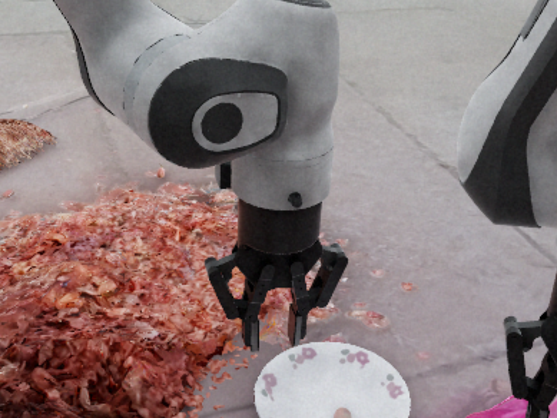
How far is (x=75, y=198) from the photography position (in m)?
1.142

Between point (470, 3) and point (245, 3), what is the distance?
5.665 feet

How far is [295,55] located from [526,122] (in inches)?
9.49

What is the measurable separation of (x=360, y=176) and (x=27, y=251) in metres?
0.510

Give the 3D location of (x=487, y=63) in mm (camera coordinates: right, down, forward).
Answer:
(477, -331, 1717)

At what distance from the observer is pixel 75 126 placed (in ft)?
4.424

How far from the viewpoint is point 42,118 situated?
4.506 feet

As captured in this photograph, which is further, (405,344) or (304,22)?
(405,344)

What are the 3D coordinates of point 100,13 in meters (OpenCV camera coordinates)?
(-0.139, -0.154, 0.609)

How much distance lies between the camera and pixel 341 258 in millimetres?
729

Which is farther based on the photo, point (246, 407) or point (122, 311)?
point (122, 311)

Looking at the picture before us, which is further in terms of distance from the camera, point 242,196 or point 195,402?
point 195,402

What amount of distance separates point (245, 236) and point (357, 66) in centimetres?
105.2

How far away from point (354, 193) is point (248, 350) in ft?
1.267

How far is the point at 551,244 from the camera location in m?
1.077

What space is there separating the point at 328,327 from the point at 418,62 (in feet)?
3.143

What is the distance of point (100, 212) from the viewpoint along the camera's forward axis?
1069 millimetres

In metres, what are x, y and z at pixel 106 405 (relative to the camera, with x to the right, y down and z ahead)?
(-0.162, 0.186, 0.761)

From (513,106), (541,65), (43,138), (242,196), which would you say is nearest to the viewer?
(541,65)

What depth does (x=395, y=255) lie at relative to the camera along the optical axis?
1.041m

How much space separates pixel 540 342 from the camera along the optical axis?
0.895m

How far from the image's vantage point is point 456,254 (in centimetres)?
104.8

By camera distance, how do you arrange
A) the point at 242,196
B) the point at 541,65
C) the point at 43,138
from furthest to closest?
the point at 43,138 > the point at 242,196 > the point at 541,65
